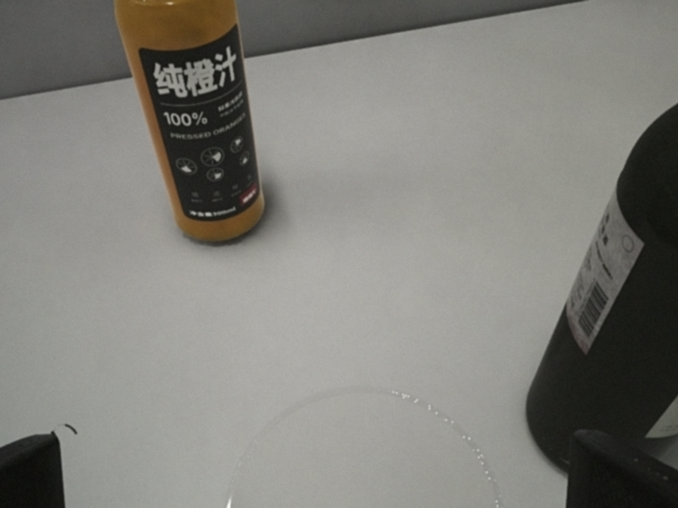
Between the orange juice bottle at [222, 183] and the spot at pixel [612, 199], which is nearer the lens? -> the spot at pixel [612, 199]
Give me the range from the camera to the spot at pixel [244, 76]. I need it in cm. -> 31cm
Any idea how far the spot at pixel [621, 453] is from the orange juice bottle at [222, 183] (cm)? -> 26cm
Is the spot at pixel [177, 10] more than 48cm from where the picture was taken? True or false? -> false
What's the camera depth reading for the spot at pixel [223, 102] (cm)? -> 30cm
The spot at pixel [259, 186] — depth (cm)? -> 36cm
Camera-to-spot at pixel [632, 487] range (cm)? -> 10cm
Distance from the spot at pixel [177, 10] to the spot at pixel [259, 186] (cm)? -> 12cm
